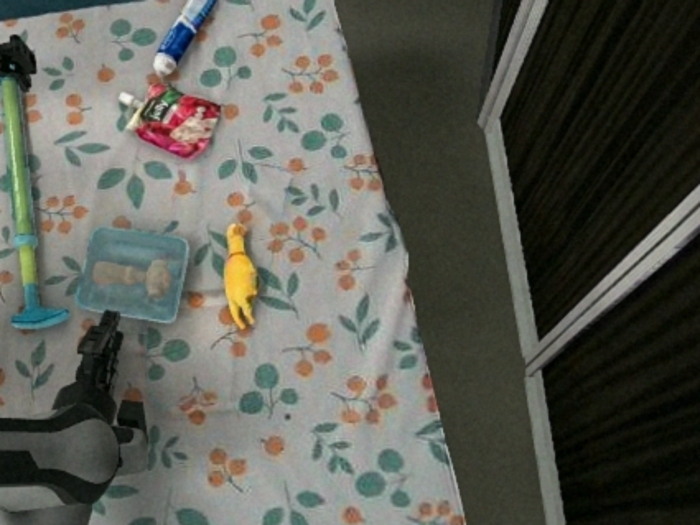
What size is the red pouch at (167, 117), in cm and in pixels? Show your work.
Actual size ≈ 12.8 cm
Opposite edges: (132, 102), (210, 135)
Size in the image = √((210 - 132)² + (135 - 102)²) = 85 px
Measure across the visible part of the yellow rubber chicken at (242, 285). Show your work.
Actual size ≈ 14.7 cm
Opposite edges: (242, 223), (242, 328)
Size in the image = 328 - 223 = 105 px
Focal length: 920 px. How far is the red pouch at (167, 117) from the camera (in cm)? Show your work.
Depth = focal length × actual size / size in the image = 920 × 12.8 / 85 = 138.5 cm
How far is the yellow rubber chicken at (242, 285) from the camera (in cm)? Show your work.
Depth = focal length × actual size / size in the image = 920 × 14.7 / 105 = 128.8 cm
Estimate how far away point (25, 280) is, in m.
1.24
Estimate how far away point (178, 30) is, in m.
1.36
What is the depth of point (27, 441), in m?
0.84
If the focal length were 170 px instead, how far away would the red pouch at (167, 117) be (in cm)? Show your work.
Depth = focal length × actual size / size in the image = 170 × 12.8 / 85 = 25.6 cm
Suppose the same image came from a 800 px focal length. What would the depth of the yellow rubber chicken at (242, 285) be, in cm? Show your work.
Depth = focal length × actual size / size in the image = 800 × 14.7 / 105 = 112.0 cm
